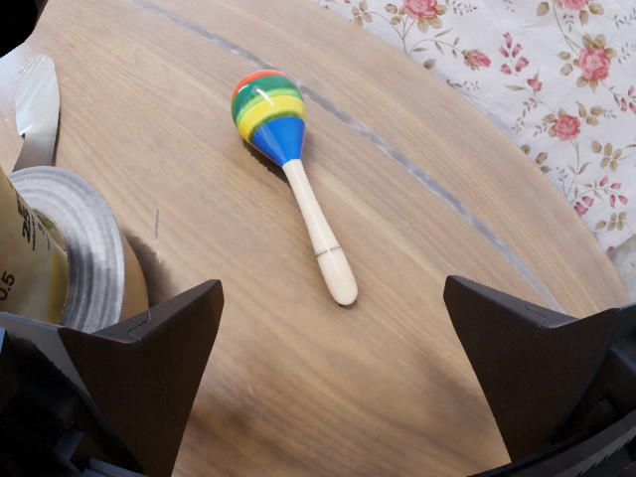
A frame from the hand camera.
Distance of the spot at x=456, y=55 from the lens in centimetres?
38.7 centimeters
Which object has the greater depth, the spot at x=240, y=184 or the spot at x=270, y=467?
The spot at x=240, y=184
Is the spot at x=493, y=430 nearer than 32 centimeters to the camera or not?
Yes
How much farther than the spot at x=518, y=358 is the spot at x=440, y=338 from the camera in centimetres?
13.0 centimeters
From this vantage point, how far off is the spot at x=111, y=87 in centimetres?
20.9 centimeters
How far would I have to move to get from the spot at x=518, y=358 to the spot at x=240, y=184 in a straight line in centimetres?
19.0 centimeters
